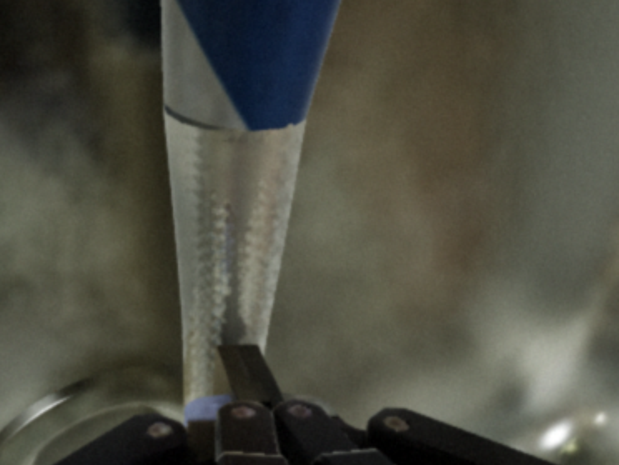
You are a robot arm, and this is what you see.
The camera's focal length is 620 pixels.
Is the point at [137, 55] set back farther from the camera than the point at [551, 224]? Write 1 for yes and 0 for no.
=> 0
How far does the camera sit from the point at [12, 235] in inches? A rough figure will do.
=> I'd estimate 6 inches.
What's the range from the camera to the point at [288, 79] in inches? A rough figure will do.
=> Looks like 5 inches.
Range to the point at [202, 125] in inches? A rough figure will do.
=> Around 5 inches.
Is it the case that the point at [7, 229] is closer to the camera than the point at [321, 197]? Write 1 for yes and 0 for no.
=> 1
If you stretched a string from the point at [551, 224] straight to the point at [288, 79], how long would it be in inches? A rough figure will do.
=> About 7 inches.
